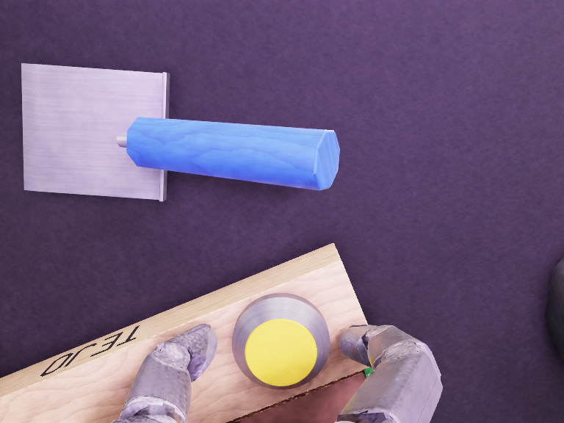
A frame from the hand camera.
Q: If you measured from the camera, would the trowel at (93, 153) or the yellow-topped disc at (289, 358) be closer? Return JSON.
A: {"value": "yellow-topped disc"}
Q: Estimate how far from the lens the spot at pixel (443, 256) is. I need it in inches. Return JSON.
A: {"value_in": 9.8}
Q: closest to cam between the spot at pixel (181, 377) and the spot at pixel (236, 34)? Return JSON.
A: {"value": "spot at pixel (181, 377)"}
